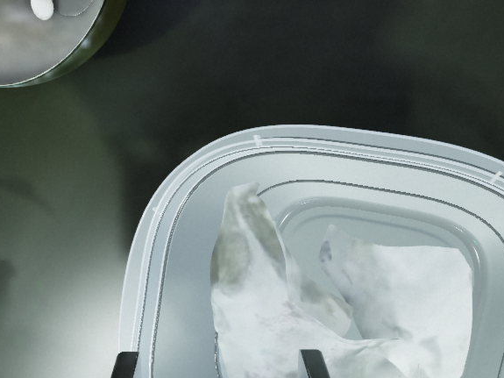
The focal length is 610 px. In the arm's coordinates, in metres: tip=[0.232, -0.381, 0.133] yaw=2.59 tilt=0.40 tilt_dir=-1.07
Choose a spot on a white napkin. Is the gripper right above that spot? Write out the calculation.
White napkin: pixel (422, 317)
Spot straight below the gripper: (277, 320)
Offset right in the image ≈ 0.057 m
Offset up in the image ≈ -0.001 m
Image right, in the arm's axes = (cos(yaw), sin(yaw)) = (cos(2.59), sin(2.59)) = (-0.852, 0.524)
Image up, in the arm's axes = (-sin(yaw), cos(yaw)) = (-0.524, -0.852)
Move = offset right · image right + offset up · image up = 0.057 · (-0.852, 0.524) + (-0.001) · (-0.524, -0.852) = (-0.048, 0.031) m
Goal = tip + move = (0.232, -0.381) + (-0.048, 0.031) = (0.184, -0.350) m
Length of the move = √((-0.048)² + 0.031²) = 0.057 m
Lined up (within 0.02 m)? 0.057 ≥ 0.02, so no
